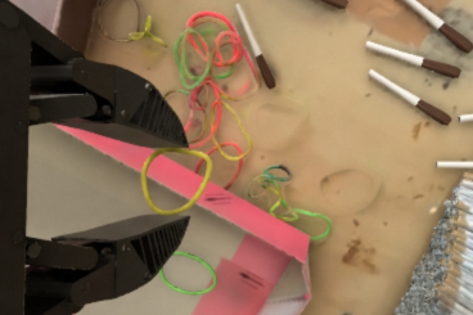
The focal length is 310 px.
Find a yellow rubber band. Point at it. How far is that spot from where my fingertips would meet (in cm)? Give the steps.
Where the fingertips would meet: pixel (169, 181), depth ≈ 18.3 cm
Yellow rubber band: pixel (194, 153), depth ≈ 17.6 cm
Ahead = object depth − fingertip depth = 17.6 − 18.3 = -0.7 cm
Right of the fingertips ≈ 1.6 cm
Down from the fingertips ≈ -1.6 cm
Straight-line distance = √(ahead² + right² + down²) = √((-0.7)² + 1.6² + (-1.6)²) = 2.4 cm
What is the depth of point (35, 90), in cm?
10.6
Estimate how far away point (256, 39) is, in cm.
23.8
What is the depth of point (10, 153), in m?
0.07
